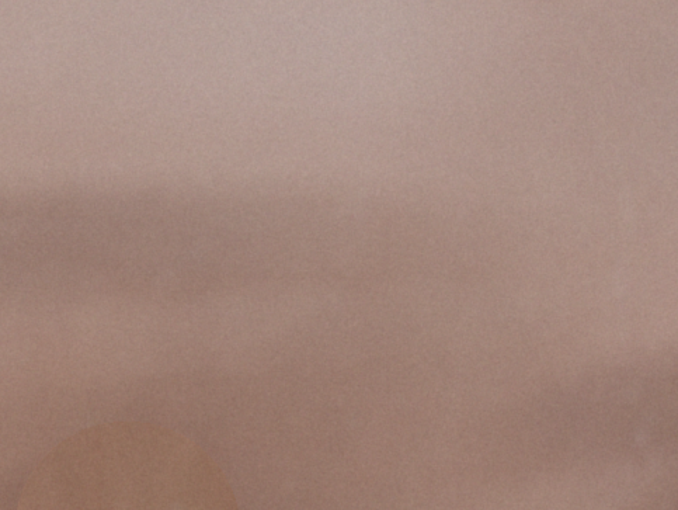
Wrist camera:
- Is it pixel (x=114, y=117) or pixel (x=343, y=291) that's closer to the camera?
= pixel (x=114, y=117)
- closest to cam between pixel (x=591, y=41) and pixel (x=313, y=176)?
= pixel (x=313, y=176)
- Along the viewing direction, how far away is pixel (x=281, y=76) (cm)?
= 36.9
- Which object lies further away from the lens, pixel (x=96, y=186) or pixel (x=673, y=252)?
= pixel (x=673, y=252)
